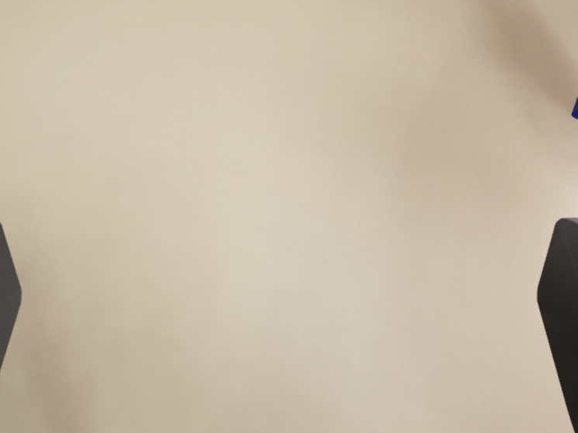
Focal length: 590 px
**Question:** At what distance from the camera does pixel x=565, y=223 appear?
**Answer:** 0.078 m

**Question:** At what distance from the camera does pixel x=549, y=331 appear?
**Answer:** 0.083 m

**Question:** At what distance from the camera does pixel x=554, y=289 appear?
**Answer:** 0.081 m

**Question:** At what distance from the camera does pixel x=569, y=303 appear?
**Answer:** 0.077 m

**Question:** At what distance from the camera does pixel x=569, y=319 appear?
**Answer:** 0.077 m

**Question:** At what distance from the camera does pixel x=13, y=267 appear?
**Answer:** 0.085 m

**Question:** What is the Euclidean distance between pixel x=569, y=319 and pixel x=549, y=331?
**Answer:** 0.006 m

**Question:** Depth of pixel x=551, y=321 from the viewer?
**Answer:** 0.082 m

